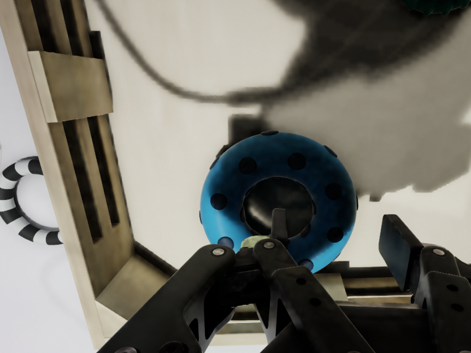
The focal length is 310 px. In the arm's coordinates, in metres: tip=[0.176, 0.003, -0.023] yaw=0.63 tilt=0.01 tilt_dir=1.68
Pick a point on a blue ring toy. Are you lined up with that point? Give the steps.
Blue ring toy: pixel (254, 162)
Spot straight below the gripper: (329, 213)
Offset right in the image ≈ -0.044 m
Offset up in the image ≈ 0.030 m
Image right, in the arm's axes = (cos(yaw), sin(yaw)) = (cos(0.63), sin(0.63)) = (0.808, 0.589)
Image up, in the arm's axes = (-sin(yaw), cos(yaw)) = (-0.589, 0.808)
Move = offset right × image right + offset up × image up = -0.044 × (0.808, 0.589) + 0.030 × (-0.589, 0.808) = (-0.053, -0.002) m
New position = tip + move = (0.176, 0.003) + (-0.053, -0.002) = (0.123, 0.001) m
Distance to move = √((-0.053)² + (-0.002)²) = 0.053 m
Lined up (within 0.02 m)? 0.053 ≥ 0.02, so no
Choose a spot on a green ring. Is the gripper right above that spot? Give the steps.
Green ring: pixel (427, 3)
Spot straight below the gripper: (329, 213)
Offset right in the image ≈ 0.043 m
Offset up in the image ≈ 0.113 m
Image right, in the arm's axes = (cos(yaw), sin(yaw)) = (cos(0.63), sin(0.63)) = (0.808, 0.589)
Image up, in the arm's axes = (-sin(yaw), cos(yaw)) = (-0.589, 0.808)
Move = offset right × image right + offset up × image up = 0.043 × (0.808, 0.589) + 0.113 × (-0.589, 0.808) = (-0.032, 0.117) m
New position = tip + move = (0.176, 0.003) + (-0.032, 0.117) = (0.144, 0.120) m
Distance to move = √((-0.032)² + 0.117²) = 0.121 m
Lined up (within 0.02 m)? 0.121 ≥ 0.02, so no
